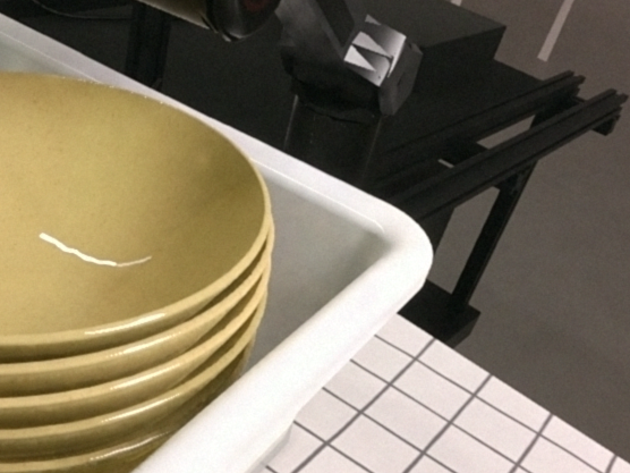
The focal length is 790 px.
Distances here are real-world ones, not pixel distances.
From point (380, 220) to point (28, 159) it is 185 millimetres.
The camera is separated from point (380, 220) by 403 millimetres.
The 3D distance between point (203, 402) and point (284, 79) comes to 804 millimetres.
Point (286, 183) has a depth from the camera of 419 millimetres.
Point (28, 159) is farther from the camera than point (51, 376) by 158 millimetres.
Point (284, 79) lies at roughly 1067 millimetres from the camera.
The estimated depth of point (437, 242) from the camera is 1458 millimetres.
